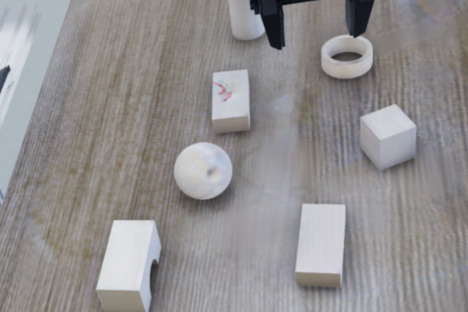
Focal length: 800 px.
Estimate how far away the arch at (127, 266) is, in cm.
54.5
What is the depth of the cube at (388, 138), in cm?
58.9
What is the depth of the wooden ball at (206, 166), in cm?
57.9
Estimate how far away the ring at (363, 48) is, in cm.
64.3
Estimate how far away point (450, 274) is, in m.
0.52
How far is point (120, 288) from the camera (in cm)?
52.1
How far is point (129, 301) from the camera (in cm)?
52.8
